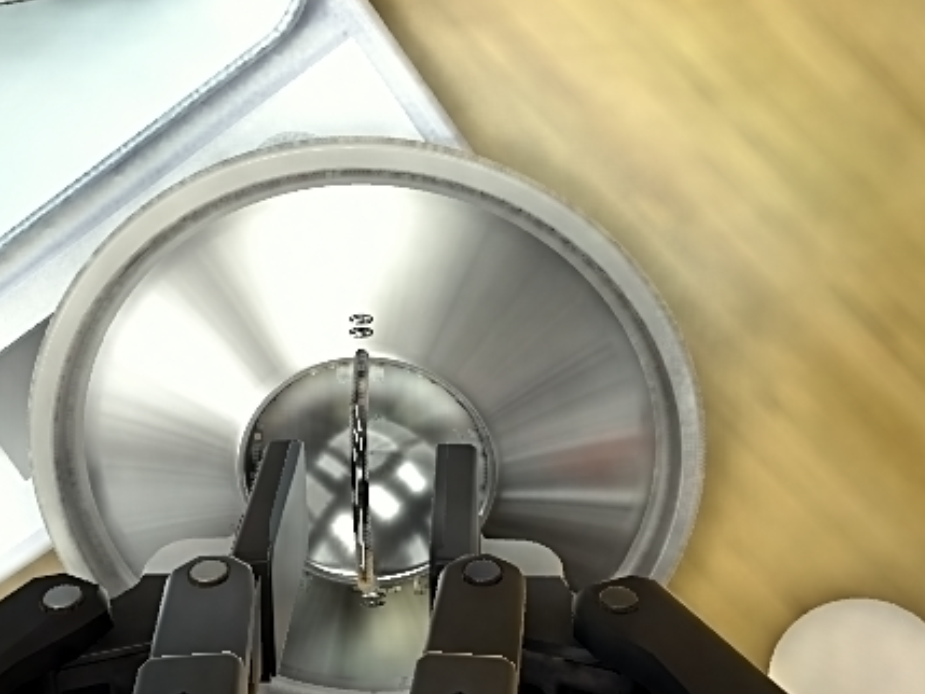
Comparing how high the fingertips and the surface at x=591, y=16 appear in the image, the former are lower.
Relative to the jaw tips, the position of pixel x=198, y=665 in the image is lower.
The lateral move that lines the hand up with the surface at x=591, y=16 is 3.9 centimeters right.
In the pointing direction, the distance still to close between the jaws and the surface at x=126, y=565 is 1.2 centimeters.
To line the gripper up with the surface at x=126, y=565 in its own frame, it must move 2.2 centimeters down.
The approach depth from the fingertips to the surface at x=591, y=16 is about 3.4 centimeters.
